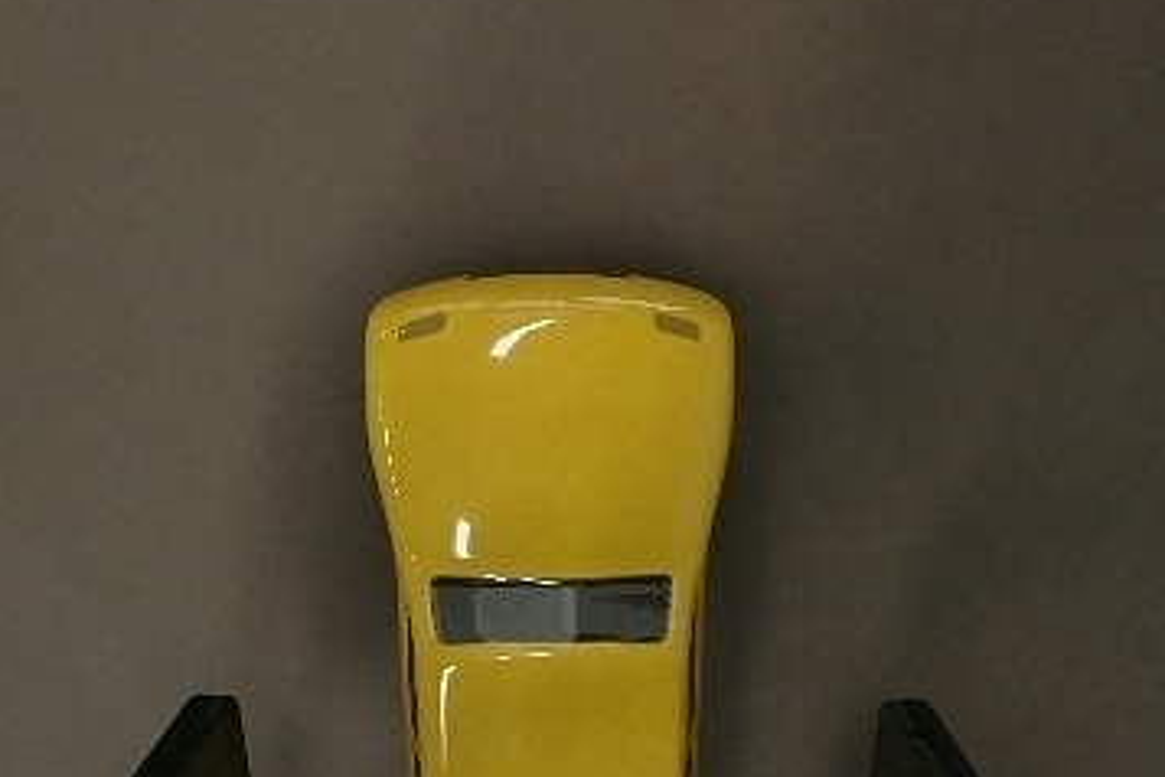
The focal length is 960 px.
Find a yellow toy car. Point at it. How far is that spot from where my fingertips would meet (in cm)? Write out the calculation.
Where the fingertips would meet: pixel (558, 725), depth ≈ 13.1 cm
Yellow toy car: pixel (517, 468), depth ≈ 11.2 cm
Ahead = object depth - fingertip depth = 11.2 - 13.1 = -1.9 cm
Right of the fingertips ≈ -0.5 cm
Down from the fingertips ≈ -4.2 cm
Total distance = √(ahead² + right² + down²) = √((-1.9)² + (-0.5)² + (-4.2)²) = 4.6 cm
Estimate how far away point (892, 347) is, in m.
0.138
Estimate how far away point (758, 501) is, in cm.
14.0
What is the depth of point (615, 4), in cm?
13.1
